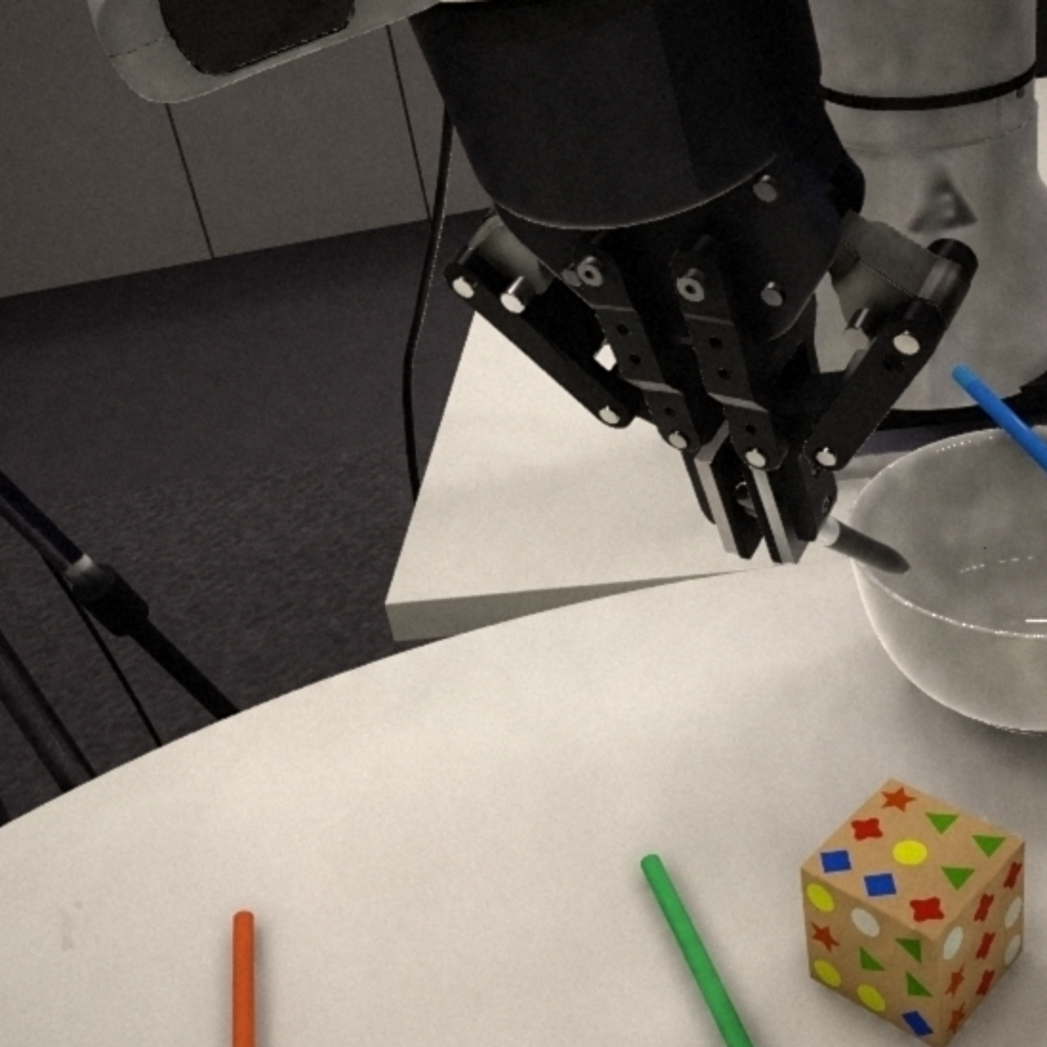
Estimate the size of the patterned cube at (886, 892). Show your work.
True size ≈ 8.0 cm
Opposite edges: (816, 852), (1012, 963)
Size in pixels = √((1012 − 816)² + (963 − 852)²) = 225 px
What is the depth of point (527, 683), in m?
0.69
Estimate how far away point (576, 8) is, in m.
0.25
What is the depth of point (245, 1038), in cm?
53.0
